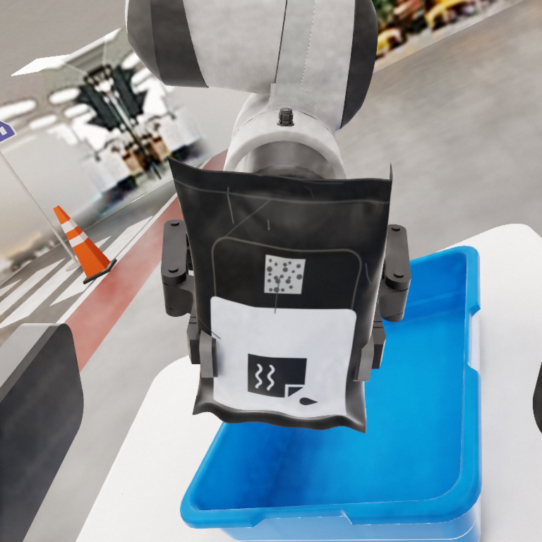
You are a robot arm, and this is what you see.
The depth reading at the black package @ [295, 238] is 18 centimeters.
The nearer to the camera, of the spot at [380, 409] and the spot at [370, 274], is the spot at [370, 274].
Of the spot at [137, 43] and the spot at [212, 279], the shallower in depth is the spot at [212, 279].
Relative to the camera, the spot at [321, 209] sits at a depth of 18 centimeters.
